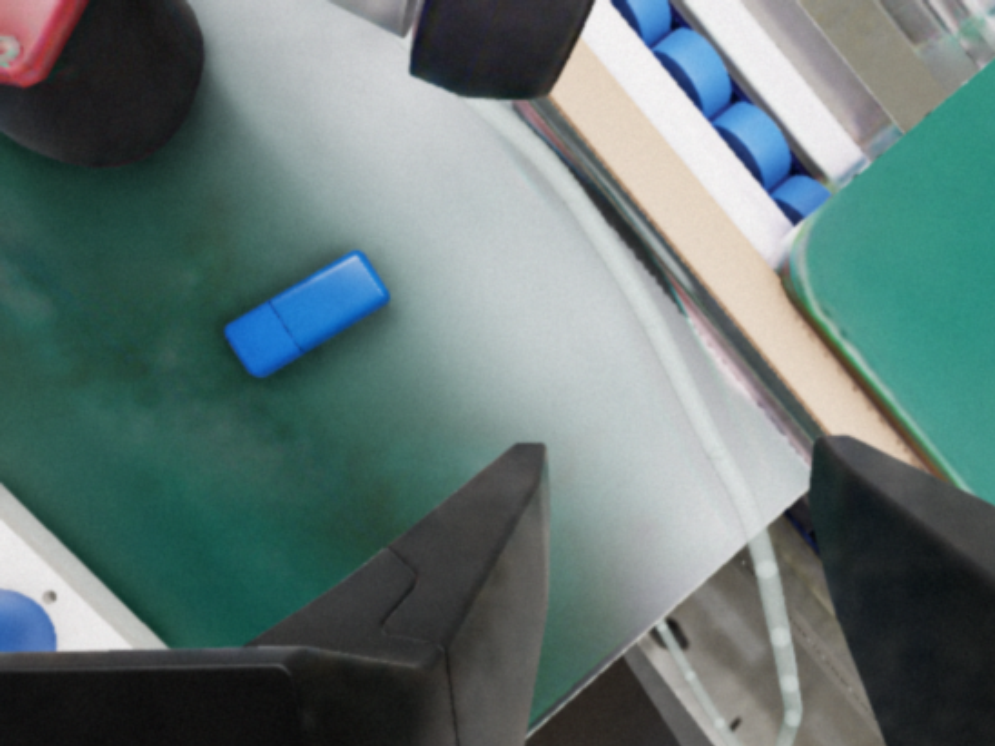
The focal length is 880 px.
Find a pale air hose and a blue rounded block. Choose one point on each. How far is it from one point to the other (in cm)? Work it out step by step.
Pale air hose: at (558, 175), depth ~ 32.8 cm
Blue rounded block: at (329, 300), depth ~ 32.4 cm
Difference in the image plane ~ 9.7 cm
Depth difference = 32.8 - 32.4 = 0.4 cm
Distance = sqrt(difference in the image plane**2 + depth difference**2) = sqrt(9.7**2 + 0.4**2) = 9.7 cm
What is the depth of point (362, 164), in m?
0.341
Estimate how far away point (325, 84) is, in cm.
34.1
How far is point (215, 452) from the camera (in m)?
0.334
